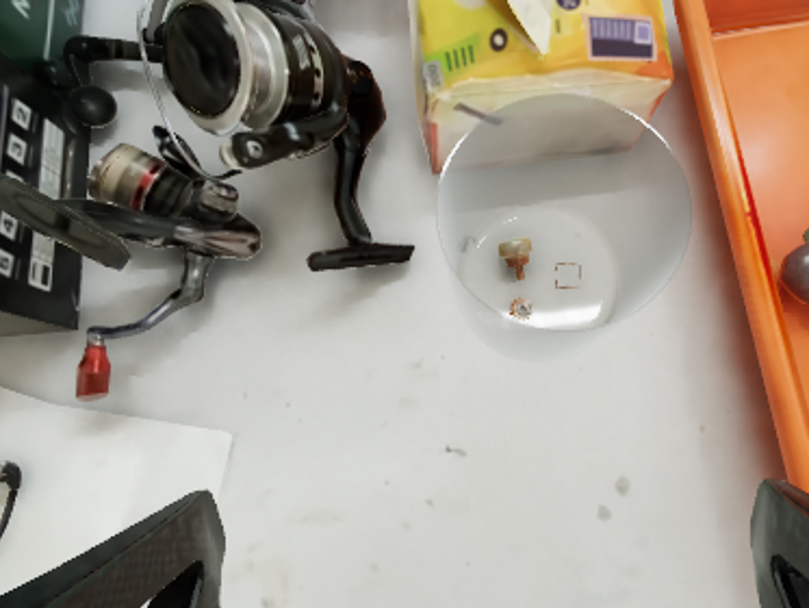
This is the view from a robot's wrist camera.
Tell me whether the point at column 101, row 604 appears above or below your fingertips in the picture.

below

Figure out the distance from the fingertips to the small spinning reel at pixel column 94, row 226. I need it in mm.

206 mm

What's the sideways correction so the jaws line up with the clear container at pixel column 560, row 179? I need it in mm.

38 mm to the right

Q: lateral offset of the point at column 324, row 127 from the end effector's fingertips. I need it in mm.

65 mm to the left

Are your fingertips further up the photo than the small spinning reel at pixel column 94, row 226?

no

